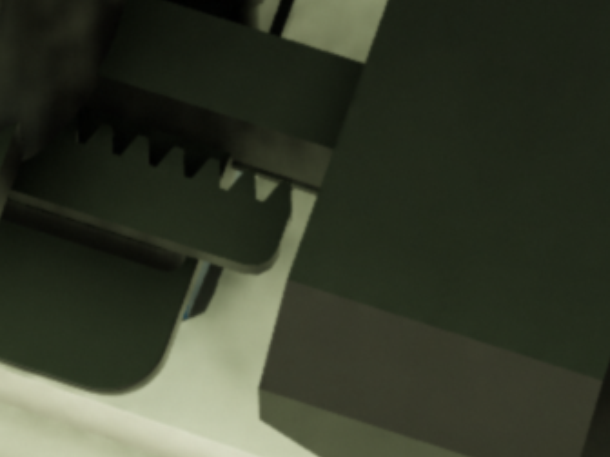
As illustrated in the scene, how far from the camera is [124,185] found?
54.3 centimetres

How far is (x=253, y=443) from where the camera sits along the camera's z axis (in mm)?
661

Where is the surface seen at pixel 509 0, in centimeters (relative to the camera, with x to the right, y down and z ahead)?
(2.1, -2.3, 53.6)

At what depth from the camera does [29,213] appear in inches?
21.88

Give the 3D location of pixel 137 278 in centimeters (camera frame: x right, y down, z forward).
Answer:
(-1.8, 0.5, 55.9)

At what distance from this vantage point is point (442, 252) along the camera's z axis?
1.728 feet

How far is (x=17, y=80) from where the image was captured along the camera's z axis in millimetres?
518

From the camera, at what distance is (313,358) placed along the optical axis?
0.529 m

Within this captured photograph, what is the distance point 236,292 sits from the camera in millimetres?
672

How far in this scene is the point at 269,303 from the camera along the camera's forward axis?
67.1cm

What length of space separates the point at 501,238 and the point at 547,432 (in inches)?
0.79

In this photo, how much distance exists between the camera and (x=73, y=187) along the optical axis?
54.3 centimetres

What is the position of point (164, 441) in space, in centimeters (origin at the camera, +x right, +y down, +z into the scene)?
(-1.8, 2.7, 66.5)
